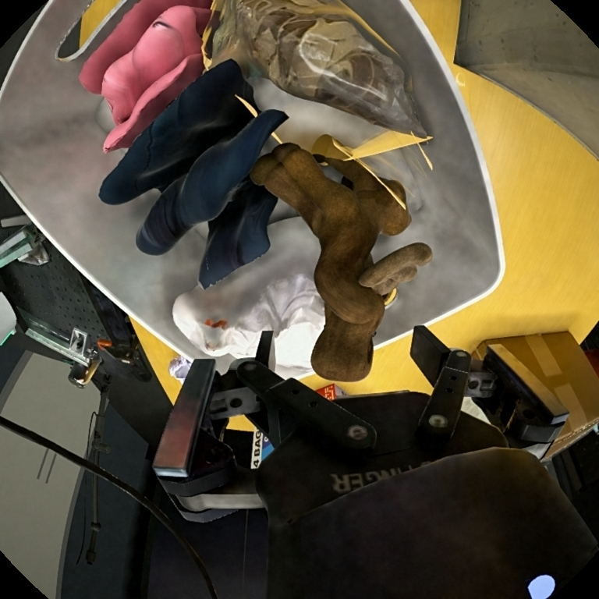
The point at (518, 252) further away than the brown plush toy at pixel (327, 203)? Yes.
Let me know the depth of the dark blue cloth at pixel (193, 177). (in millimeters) 166
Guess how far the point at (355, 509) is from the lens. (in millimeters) 34
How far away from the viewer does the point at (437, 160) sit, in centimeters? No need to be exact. 18
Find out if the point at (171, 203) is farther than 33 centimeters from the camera No.
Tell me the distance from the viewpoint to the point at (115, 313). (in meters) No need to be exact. 0.43
